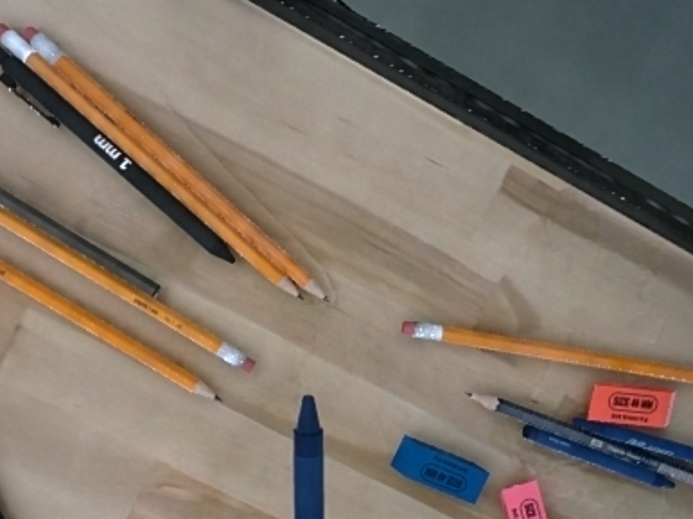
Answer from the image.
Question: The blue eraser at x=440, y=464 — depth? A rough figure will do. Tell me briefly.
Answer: It's 24 centimetres away.

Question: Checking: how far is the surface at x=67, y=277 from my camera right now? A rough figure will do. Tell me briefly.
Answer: Close to 23 centimetres.

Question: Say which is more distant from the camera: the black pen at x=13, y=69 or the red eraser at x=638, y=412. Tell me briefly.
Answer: The red eraser lies farther out.

